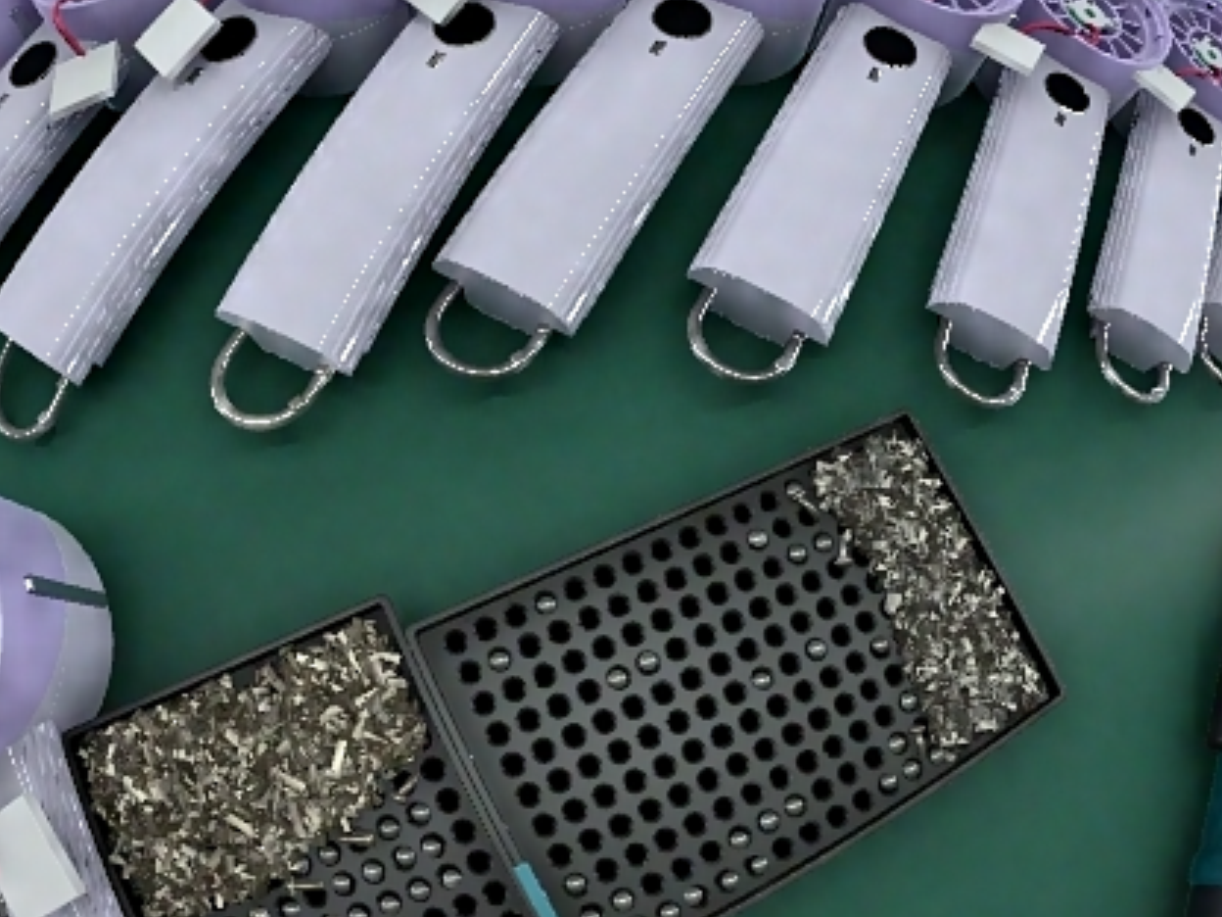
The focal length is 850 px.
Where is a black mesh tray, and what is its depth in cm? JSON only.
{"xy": [685, 727], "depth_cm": 17.8}
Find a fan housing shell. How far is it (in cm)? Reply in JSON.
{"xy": [133, 204], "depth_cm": 16.9}
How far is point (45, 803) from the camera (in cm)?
11.8
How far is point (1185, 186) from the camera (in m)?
0.258
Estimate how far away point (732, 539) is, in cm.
19.5
